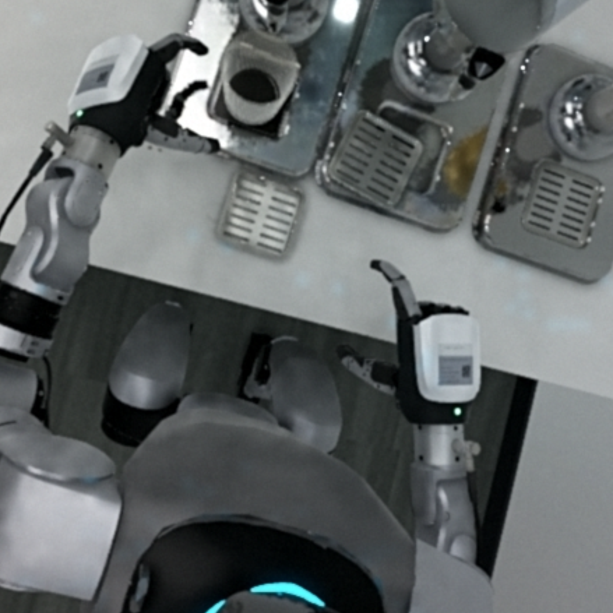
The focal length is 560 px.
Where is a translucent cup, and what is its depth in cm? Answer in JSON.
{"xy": [252, 66], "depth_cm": 71.5}
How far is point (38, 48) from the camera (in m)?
0.70
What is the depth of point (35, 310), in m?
0.49
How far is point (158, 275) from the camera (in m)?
0.72
